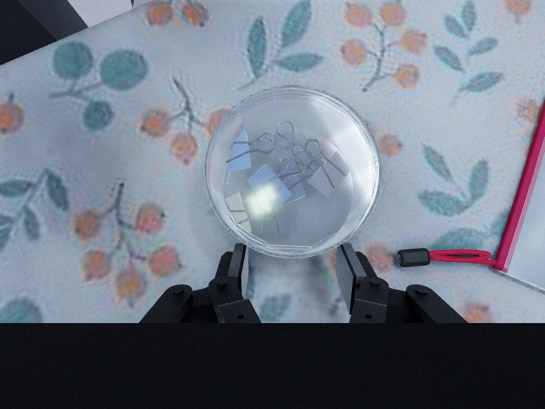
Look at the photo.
Centering the tool tip on pixel (519, 314) calls for a sideways translation of 6 inches to the right.
The approach-axis offset between the TCP and pixel (292, 75) is 4 inches.
The horizontal offset in the image from the tool tip to pixel (28, 249) is 7 inches to the left.
